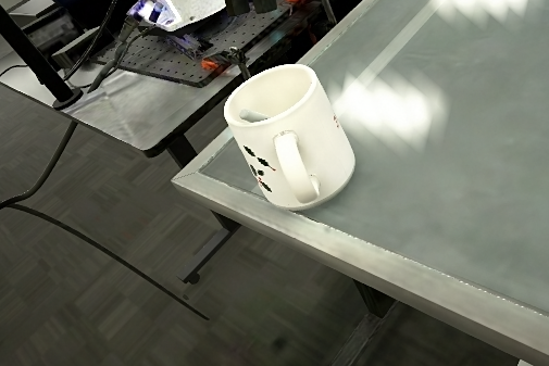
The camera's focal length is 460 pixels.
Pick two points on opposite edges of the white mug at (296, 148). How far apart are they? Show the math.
Actual size ≈ 13.6 cm
Opposite edges: (259, 73), (323, 202)
Size in the image = sqrt((323 - 259)^2 + (202 - 73)^2) = 144 px
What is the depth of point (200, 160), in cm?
56.2
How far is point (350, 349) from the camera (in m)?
1.400
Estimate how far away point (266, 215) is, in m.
0.451
